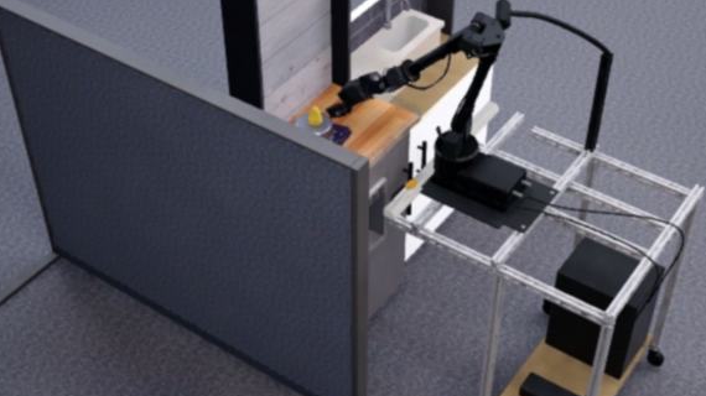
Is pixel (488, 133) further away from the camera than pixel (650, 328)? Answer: Yes
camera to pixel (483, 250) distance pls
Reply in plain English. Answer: Roughly 3.16 m from the viewpoint.
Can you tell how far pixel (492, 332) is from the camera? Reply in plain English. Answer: I'd say 2.43 m.
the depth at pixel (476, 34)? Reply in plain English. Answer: The camera is 2.17 m from pixel (476, 34).
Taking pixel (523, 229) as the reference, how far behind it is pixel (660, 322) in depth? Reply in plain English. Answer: Pixel (660, 322) is 0.39 m farther back.
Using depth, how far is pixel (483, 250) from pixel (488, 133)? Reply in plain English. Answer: I'd say 0.53 m.
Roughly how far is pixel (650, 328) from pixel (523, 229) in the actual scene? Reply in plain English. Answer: Straight line: 0.77 m.
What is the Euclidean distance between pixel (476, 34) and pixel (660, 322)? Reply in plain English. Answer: Somewhere around 1.00 m.
